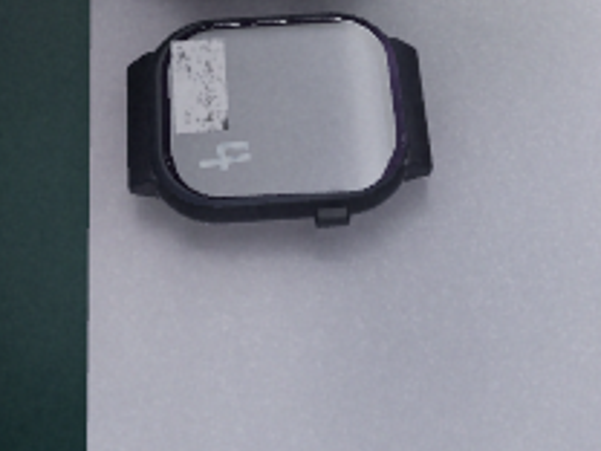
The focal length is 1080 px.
**Has the black smartwatch at (353, 145) got more than 30 centimetres of space between it and the camera?**
no

**For this image, determine the depth of point (192, 224).**
About 20.4 centimetres from the camera.

**What is the Euclidean distance between the black smartwatch at (353, 145) and point (559, 383)?**
About 5.6 centimetres.

**Depth reading at point (105, 108)?**
21.3 centimetres from the camera.

**What's the distance to point (391, 365) from the camera position?**
It's about 19.4 centimetres away.

**Based on this photo, what's the distance between point (157, 56) and point (192, 224)?**
They're about 3.2 centimetres apart.

**the depth at point (405, 56)?**
20.6 centimetres or so.

